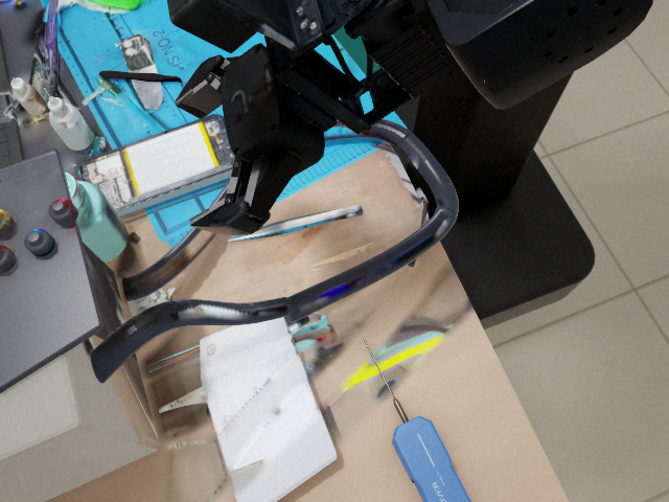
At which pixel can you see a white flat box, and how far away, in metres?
(267, 465), 0.518 metres

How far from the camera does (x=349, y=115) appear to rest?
1.390ft

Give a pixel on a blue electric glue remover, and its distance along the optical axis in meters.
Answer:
(419,441), 0.522 meters

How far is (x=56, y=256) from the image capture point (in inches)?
16.70

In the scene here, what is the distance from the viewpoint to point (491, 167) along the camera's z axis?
1.076 m

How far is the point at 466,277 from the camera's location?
1.169 metres

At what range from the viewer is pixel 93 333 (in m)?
0.405

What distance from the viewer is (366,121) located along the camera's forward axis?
439 millimetres

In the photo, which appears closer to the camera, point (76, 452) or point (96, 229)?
point (76, 452)

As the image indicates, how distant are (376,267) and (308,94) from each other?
0.718ft

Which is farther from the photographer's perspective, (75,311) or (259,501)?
(259,501)

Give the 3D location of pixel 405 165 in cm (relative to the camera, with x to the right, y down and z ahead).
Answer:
(15.2, -18.4, 127.5)

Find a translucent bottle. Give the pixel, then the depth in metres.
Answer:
[83,138], 0.666 metres

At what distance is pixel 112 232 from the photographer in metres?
0.593

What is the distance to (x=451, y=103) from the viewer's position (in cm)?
92.5

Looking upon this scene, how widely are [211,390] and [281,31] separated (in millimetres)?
334

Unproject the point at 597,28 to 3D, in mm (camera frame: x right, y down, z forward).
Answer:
(141, -119, 317)

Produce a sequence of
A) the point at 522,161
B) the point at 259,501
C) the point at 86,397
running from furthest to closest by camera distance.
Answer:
the point at 522,161 → the point at 259,501 → the point at 86,397

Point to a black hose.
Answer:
(390, 132)

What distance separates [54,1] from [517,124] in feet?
2.305

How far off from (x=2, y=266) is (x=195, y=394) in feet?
0.670
